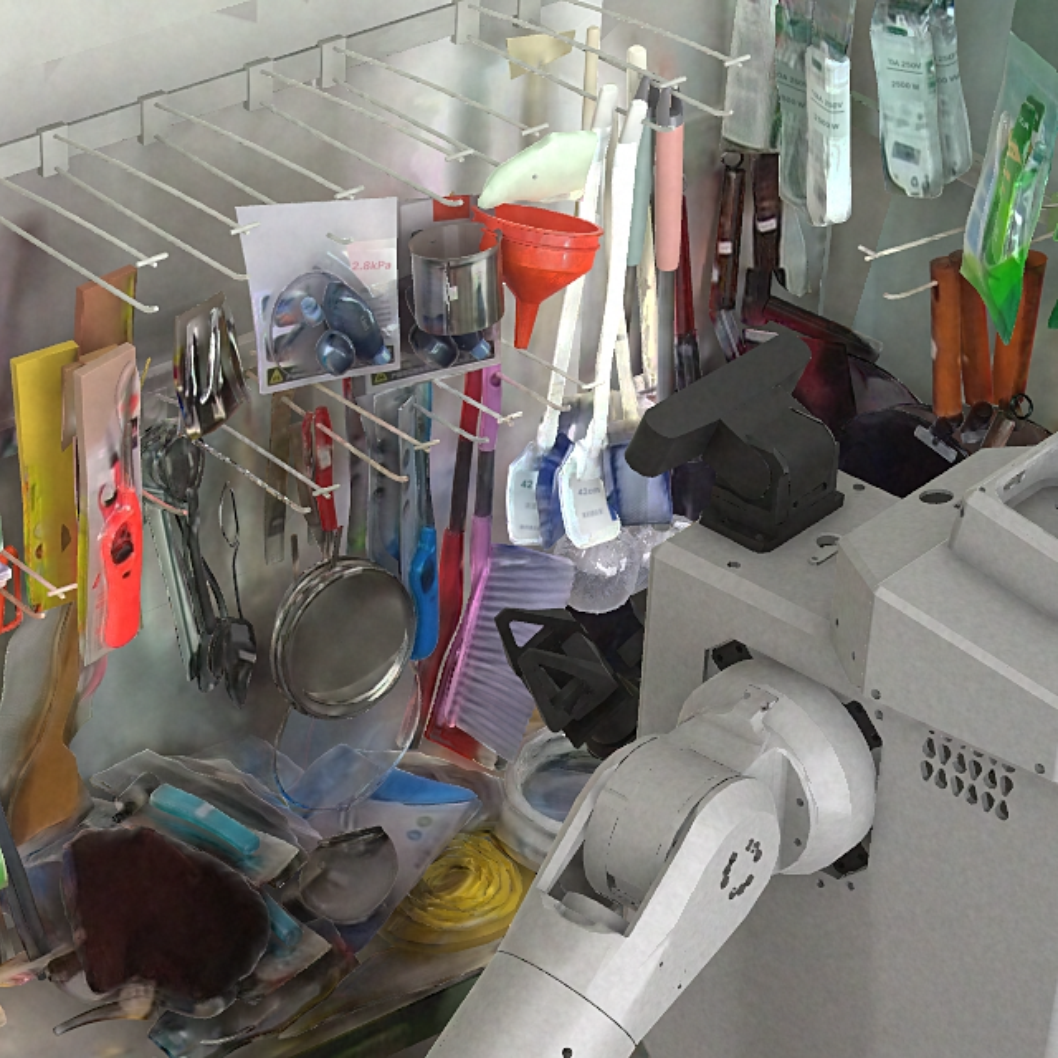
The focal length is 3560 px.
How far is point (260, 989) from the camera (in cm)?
339.1
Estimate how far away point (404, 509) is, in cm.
343.9
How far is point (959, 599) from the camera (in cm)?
235.0
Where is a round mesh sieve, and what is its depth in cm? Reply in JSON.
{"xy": [341, 625], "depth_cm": 346.8}
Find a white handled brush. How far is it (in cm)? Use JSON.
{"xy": [541, 513], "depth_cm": 351.1}
